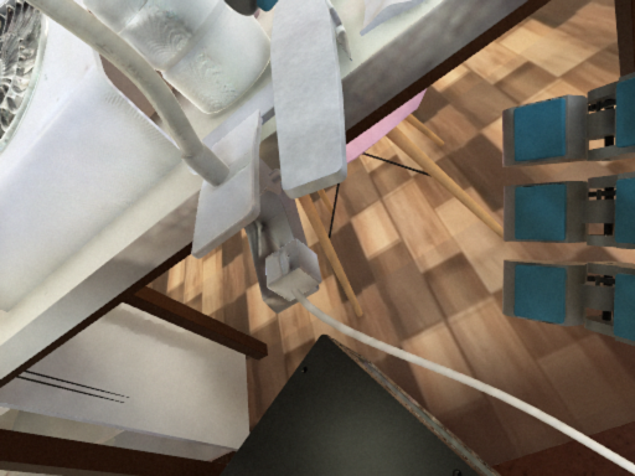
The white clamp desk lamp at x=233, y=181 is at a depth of 120 millimeters.
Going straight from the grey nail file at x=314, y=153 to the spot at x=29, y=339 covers 203 millimeters.
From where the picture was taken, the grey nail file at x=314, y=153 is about 107 millimeters away.
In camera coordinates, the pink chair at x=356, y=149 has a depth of 676 millimeters.
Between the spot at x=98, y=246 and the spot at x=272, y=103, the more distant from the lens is the spot at x=98, y=246.
